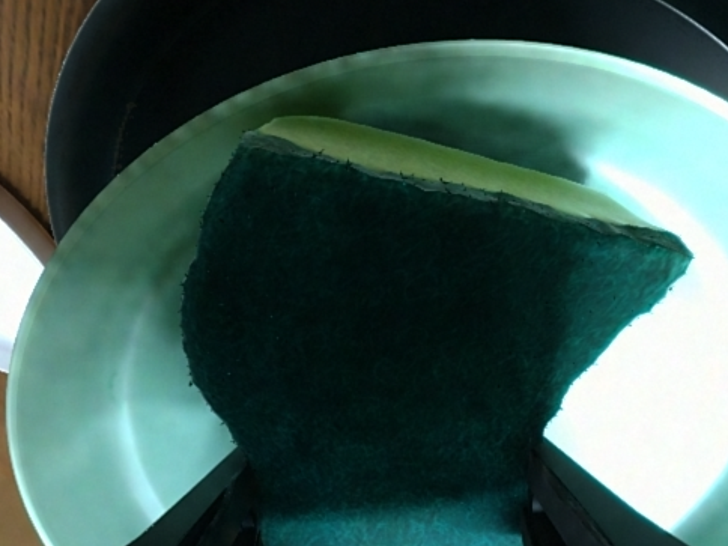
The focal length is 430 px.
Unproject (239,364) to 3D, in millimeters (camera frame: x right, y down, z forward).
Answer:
(-19, 15, 68)

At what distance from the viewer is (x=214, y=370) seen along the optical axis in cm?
6.9

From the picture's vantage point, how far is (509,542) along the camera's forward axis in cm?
8.4

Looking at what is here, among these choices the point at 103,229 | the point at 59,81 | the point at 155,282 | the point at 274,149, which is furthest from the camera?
the point at 59,81

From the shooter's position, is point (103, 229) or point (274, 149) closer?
point (274, 149)

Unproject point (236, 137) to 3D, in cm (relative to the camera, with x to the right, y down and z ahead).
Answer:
(-2.1, -2.2, 7.3)

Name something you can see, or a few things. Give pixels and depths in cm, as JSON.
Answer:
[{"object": "green sponge", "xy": [318, 319], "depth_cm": 6.2}]

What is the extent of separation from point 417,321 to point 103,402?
3.37 inches

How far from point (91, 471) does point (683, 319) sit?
0.15 meters

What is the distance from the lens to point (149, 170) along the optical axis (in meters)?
0.07

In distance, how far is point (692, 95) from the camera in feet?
0.21

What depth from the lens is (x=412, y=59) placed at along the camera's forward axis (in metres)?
0.06

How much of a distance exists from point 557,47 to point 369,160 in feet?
0.10

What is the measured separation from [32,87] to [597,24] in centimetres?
22.6

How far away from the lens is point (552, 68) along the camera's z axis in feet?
0.21

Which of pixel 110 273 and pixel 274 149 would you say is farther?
pixel 110 273

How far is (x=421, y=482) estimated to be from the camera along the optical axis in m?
0.08

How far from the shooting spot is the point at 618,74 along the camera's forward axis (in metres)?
0.06
